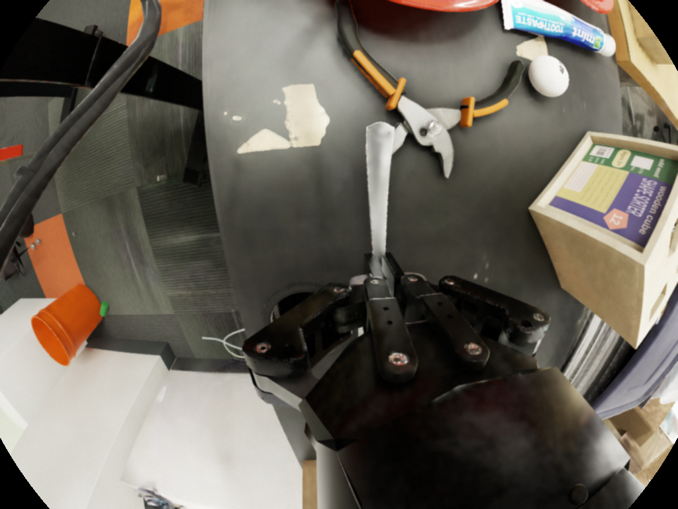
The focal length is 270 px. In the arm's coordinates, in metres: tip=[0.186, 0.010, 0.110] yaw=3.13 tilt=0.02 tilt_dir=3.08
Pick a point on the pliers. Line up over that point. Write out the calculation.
Pliers: at (425, 131)
Going straight down, the gripper lands at: (365, 242)
Gap right in the image: about 0.044 m
Gap up in the image: about 0.090 m
Image right, in the arm's axes = (cos(yaw), sin(yaw)) = (cos(3.13), sin(3.13)) = (-1.000, 0.012)
Image up, in the arm's axes = (-sin(yaw), cos(yaw)) = (-0.012, -1.000)
Move = gap right * image right + gap up * image up = 0.044 * (-1.000, 0.012) + 0.090 * (-0.012, -1.000) = (-0.045, -0.089) m
New position = tip + move = (0.186, 0.010) + (-0.045, -0.089) = (0.141, -0.079) m
Length of the move = sqrt((-0.045)^2 + (-0.089)^2) = 0.100 m
Lined up before moving (within 0.02 m)? 0.100 >= 0.02, so no
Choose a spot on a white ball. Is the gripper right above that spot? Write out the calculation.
White ball: at (544, 80)
Going straight down, the gripper lands at: (365, 242)
Gap right in the image: about 0.153 m
Gap up in the image: about 0.152 m
Image right, in the arm's axes = (cos(yaw), sin(yaw)) = (cos(3.13), sin(3.13)) = (-1.000, 0.012)
Image up, in the arm's axes = (-sin(yaw), cos(yaw)) = (-0.012, -1.000)
Move = gap right * image right + gap up * image up = 0.153 * (-1.000, 0.012) + 0.152 * (-0.012, -1.000) = (-0.155, -0.150) m
New position = tip + move = (0.186, 0.010) + (-0.155, -0.150) = (0.031, -0.140) m
Length of the move = sqrt((-0.155)^2 + (-0.150)^2) = 0.216 m
Lined up (within 0.02 m)? 0.216 >= 0.02, so no
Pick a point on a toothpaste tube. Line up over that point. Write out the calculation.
Toothpaste tube: at (520, 15)
Going straight down, the gripper lands at: (365, 242)
Gap right in the image: about 0.145 m
Gap up in the image: about 0.220 m
Image right, in the arm's axes = (cos(yaw), sin(yaw)) = (cos(3.13), sin(3.13)) = (-1.000, 0.012)
Image up, in the arm's axes = (-sin(yaw), cos(yaw)) = (-0.012, -1.000)
Move = gap right * image right + gap up * image up = 0.145 * (-1.000, 0.012) + 0.220 * (-0.012, -1.000) = (-0.148, -0.218) m
New position = tip + move = (0.186, 0.010) + (-0.148, -0.218) = (0.038, -0.208) m
Length of the move = sqrt((-0.148)^2 + (-0.218)^2) = 0.263 m
Lined up before moving (within 0.02 m)? 0.263 >= 0.02, so no
